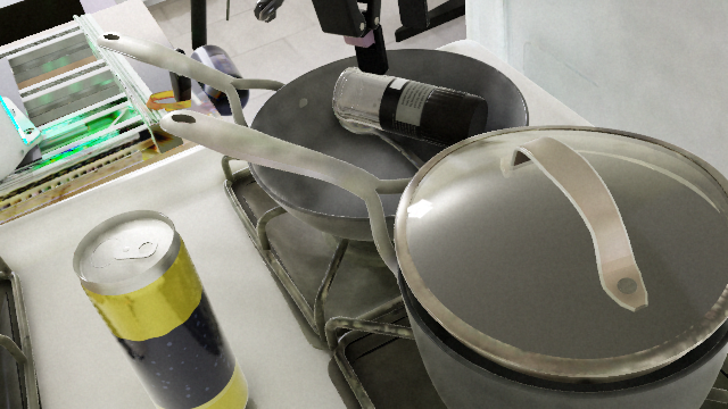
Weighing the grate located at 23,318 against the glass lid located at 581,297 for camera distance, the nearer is the glass lid.
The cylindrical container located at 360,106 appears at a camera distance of 57.0cm.
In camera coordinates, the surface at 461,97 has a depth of 54.2cm.
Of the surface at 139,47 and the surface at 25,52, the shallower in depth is the surface at 139,47.
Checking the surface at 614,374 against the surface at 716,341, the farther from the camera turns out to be the surface at 716,341.
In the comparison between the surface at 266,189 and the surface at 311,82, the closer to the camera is the surface at 266,189.
